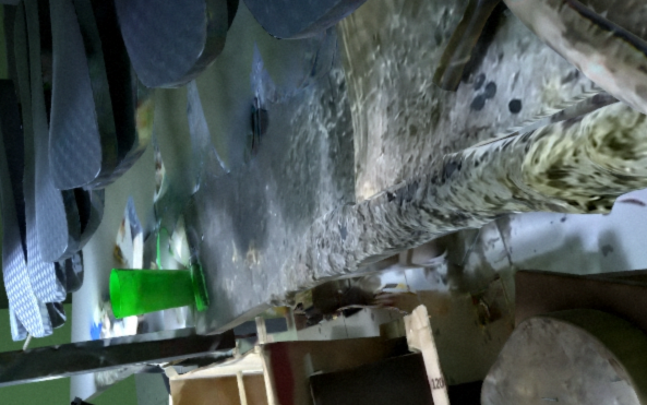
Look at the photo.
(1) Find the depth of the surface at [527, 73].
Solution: 42.3 centimetres.
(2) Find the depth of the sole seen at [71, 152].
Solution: 34.6 centimetres.
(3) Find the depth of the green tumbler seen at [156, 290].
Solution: 95.0 centimetres.
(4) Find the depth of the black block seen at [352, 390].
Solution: 86.7 centimetres.
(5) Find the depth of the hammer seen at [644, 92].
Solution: 32.6 centimetres.
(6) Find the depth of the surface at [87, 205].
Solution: 42.0 centimetres.
